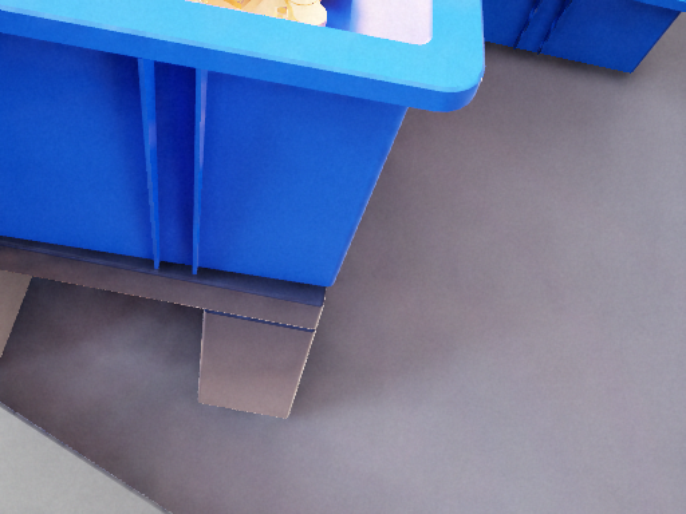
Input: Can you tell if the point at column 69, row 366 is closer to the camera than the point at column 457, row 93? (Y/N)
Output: N
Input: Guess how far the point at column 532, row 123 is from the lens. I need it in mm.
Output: The range from the camera to the point at column 532, row 123 is 971 millimeters.
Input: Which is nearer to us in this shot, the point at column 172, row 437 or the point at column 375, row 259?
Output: Measured from the camera, the closer of the point at column 172, row 437 and the point at column 375, row 259 is the point at column 172, row 437.
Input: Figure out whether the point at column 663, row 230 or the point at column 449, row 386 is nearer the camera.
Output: Between the point at column 449, row 386 and the point at column 663, row 230, the one closer to the camera is the point at column 449, row 386.
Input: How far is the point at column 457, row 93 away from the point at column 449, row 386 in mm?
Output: The segment joining the point at column 457, row 93 and the point at column 449, row 386 has a length of 457 millimeters.
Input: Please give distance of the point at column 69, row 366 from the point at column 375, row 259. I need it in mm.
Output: A straight line from the point at column 69, row 366 to the point at column 375, row 259 would be 306 millimeters long.
